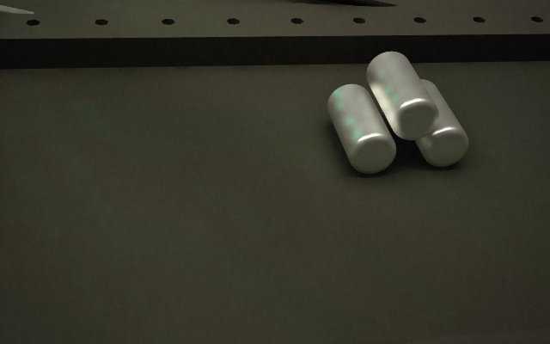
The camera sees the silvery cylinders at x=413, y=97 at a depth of 30.9 cm.
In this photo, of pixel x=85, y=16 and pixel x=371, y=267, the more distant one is pixel x=85, y=16.
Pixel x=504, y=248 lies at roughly 29.6 cm from the camera.
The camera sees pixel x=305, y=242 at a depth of 29.1 cm.
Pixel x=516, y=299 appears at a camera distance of 27.7 cm.
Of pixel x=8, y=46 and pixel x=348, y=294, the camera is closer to pixel x=348, y=294.
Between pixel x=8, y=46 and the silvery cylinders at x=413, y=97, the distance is 15.1 cm.
